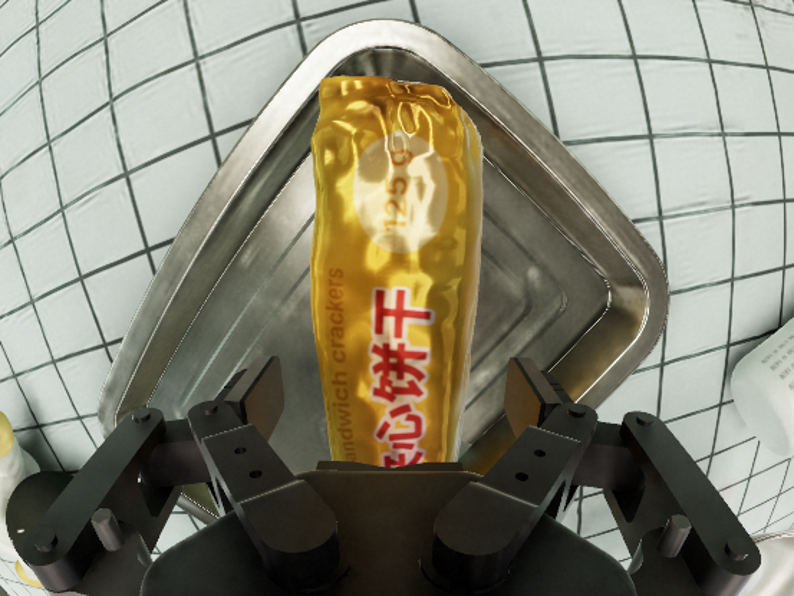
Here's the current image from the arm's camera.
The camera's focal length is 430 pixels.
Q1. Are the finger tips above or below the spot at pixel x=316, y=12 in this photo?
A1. Below.

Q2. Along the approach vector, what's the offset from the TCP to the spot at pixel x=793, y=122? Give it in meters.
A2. 0.031 m.

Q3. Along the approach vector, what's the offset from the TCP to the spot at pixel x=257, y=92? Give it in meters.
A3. 0.030 m.

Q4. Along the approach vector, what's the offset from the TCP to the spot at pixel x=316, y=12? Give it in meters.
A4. 0.030 m.

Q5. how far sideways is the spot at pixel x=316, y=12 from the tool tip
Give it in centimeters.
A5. 3.1 cm left.

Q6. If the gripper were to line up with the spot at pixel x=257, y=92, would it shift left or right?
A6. Left.

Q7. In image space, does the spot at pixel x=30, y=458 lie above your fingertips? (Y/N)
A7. N.

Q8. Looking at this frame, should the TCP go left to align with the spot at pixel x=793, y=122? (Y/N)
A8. N.

